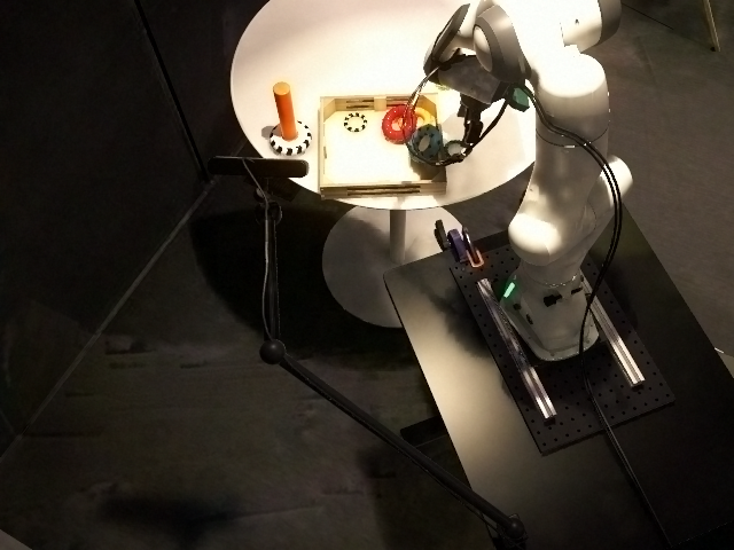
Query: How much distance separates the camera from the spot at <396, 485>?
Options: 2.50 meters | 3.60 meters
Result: 2.50 meters
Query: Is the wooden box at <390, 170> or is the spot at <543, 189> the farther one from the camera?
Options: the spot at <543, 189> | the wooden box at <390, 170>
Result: the wooden box at <390, 170>
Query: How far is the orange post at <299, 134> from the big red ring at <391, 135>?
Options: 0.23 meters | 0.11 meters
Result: 0.23 meters
